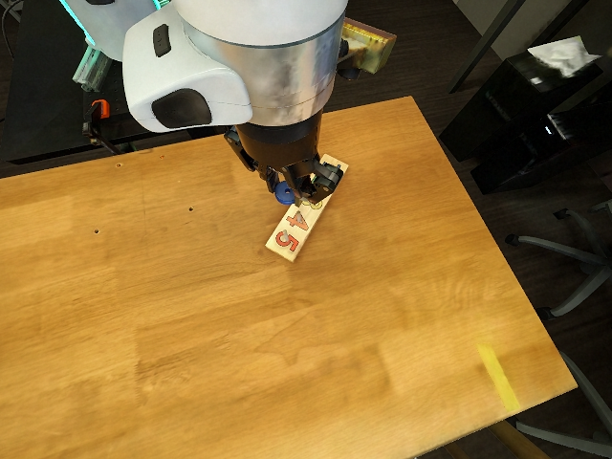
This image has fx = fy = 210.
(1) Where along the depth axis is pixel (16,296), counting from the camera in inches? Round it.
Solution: 13
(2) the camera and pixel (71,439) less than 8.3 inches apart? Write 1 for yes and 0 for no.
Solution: 0
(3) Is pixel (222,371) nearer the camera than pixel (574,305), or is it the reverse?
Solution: pixel (222,371)
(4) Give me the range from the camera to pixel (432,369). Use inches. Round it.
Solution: 13
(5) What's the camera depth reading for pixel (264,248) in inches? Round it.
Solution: 15
